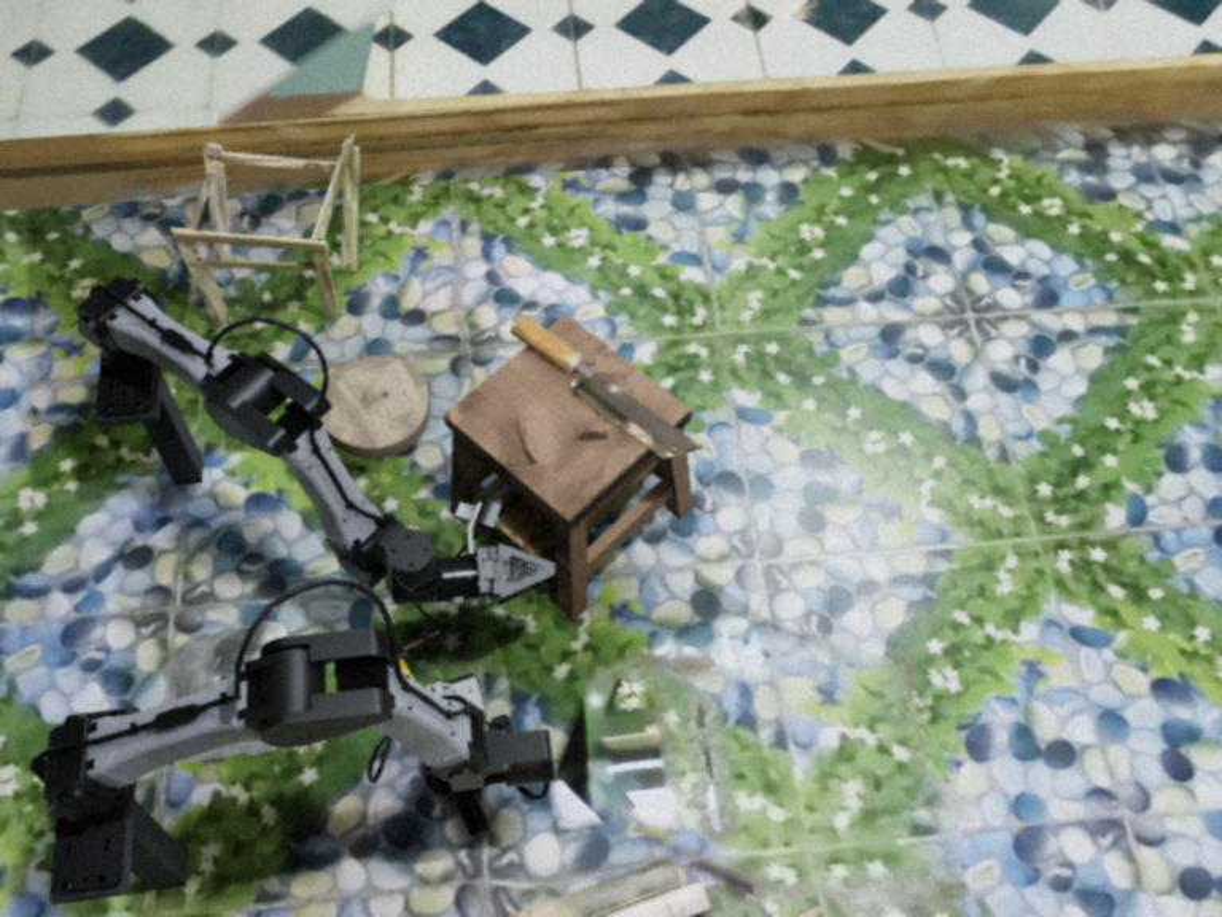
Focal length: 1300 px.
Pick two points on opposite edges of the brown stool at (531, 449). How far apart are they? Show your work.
True span ≈ 31.1 cm
Opposite edges: (469, 393), (628, 536)
Span in the image = √((628 - 469)² + (536 - 393)²) = 214 px
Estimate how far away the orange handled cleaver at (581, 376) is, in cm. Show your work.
True span ≈ 30.5 cm
Opposite edges: (512, 323), (682, 453)
Span in the image = √((682 - 512)² + (453 - 323)²) = 214 px
Distance from the camera = focal length · true span / span in the image = 1300 · 30.5 / 214 = 185.3 cm
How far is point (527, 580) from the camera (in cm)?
164.1
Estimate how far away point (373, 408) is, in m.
2.05
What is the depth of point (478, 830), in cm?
169.5
